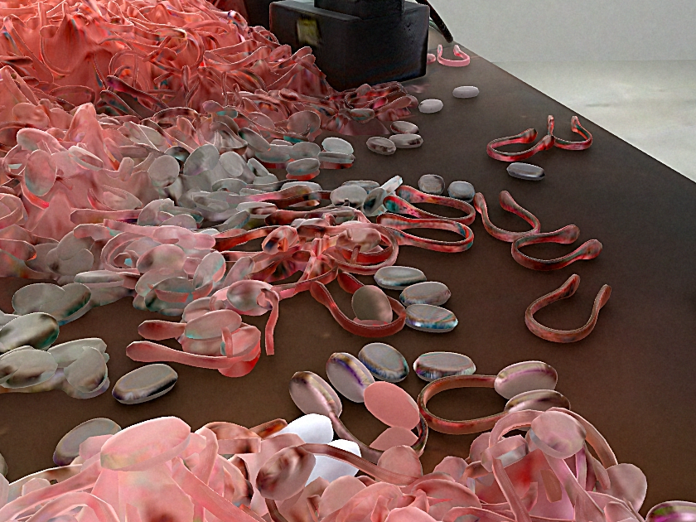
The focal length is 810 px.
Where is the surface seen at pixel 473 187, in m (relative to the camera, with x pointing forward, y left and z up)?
(0.352, -0.055, 0.032)

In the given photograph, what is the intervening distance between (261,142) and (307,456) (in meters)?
0.22

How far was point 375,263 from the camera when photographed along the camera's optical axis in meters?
0.30

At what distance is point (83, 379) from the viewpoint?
22.5 centimetres

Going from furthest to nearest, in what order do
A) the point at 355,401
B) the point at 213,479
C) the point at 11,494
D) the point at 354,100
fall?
the point at 354,100, the point at 355,401, the point at 11,494, the point at 213,479

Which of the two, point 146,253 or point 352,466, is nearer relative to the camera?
point 352,466

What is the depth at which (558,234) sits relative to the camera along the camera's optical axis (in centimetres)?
31.0

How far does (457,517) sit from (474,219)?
0.605ft

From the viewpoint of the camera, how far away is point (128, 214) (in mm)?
306

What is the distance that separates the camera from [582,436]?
0.18 meters

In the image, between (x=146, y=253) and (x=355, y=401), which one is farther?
(x=146, y=253)

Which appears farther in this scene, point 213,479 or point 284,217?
point 284,217

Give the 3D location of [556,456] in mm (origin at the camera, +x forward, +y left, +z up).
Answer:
(173, -45, -43)

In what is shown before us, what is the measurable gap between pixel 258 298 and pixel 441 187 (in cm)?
12.1

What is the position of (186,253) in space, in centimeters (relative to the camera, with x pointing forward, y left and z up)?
(28.0, 5.4, 0.3)

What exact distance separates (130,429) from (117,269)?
127 millimetres

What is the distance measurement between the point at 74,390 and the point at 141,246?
0.07m

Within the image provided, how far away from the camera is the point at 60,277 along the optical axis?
0.922 feet

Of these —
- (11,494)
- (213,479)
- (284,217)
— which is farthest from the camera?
(284,217)

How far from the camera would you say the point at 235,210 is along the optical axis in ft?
1.08

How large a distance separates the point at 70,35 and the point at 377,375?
0.889 ft

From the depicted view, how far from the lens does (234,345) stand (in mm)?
235

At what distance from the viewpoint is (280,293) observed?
10.56 inches
